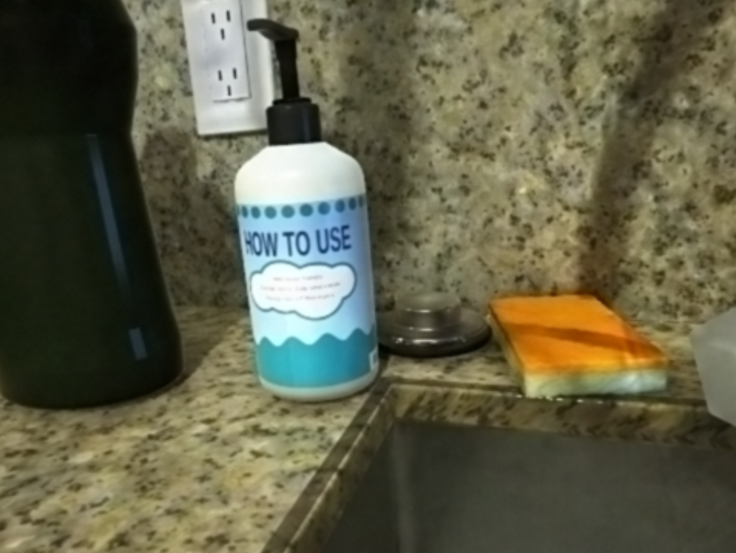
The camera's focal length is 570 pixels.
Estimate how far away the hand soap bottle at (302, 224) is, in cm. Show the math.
Physical span ~ 18.3 cm
Edges: (285, 26), (319, 401)
Span in the image = sqrt((319 - 285)**2 + (401 - 26)**2) = 377 px
Depth = focal length * physical span / span in the image = 570 * 18.3 / 377 = 27.7 cm
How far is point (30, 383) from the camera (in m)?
0.30
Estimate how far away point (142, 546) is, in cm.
19.9
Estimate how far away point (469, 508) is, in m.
0.31
